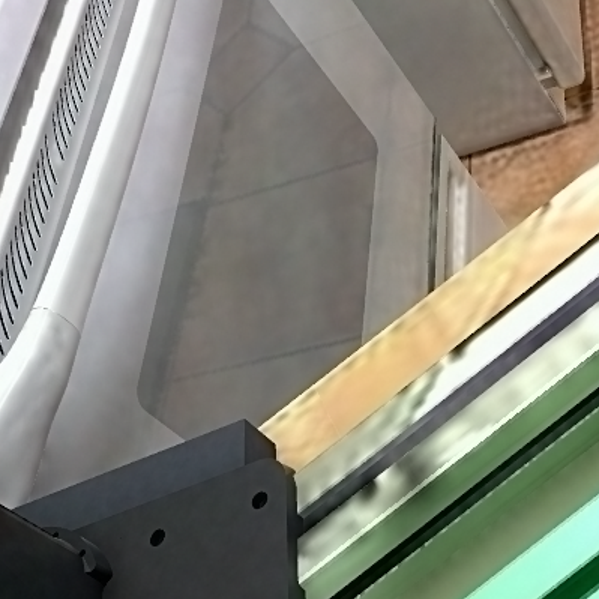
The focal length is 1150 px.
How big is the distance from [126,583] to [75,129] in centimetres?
45.2

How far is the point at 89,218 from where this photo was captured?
2.259 feet

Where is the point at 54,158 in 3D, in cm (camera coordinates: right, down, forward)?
(-15.8, -9.2, 75.7)

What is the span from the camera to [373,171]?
1179 millimetres

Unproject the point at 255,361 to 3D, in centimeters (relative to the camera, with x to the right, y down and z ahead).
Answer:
(-3.3, 4.7, 90.6)

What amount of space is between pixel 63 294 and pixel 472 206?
84.7cm

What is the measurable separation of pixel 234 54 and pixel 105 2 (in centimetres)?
16.6

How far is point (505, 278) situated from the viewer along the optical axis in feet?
1.41

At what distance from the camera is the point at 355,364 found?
0.45 m

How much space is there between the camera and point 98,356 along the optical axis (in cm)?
74.8

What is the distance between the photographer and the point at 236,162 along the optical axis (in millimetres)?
947

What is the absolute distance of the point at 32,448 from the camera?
0.64m

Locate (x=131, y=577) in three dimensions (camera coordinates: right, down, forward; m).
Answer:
(-0.054, 0.090, 0.388)

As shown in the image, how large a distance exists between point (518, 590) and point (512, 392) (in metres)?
0.06

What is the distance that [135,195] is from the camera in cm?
81.9

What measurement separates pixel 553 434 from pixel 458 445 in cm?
3.3

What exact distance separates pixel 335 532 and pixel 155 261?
48.6 centimetres

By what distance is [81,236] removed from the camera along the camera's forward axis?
68.1 cm
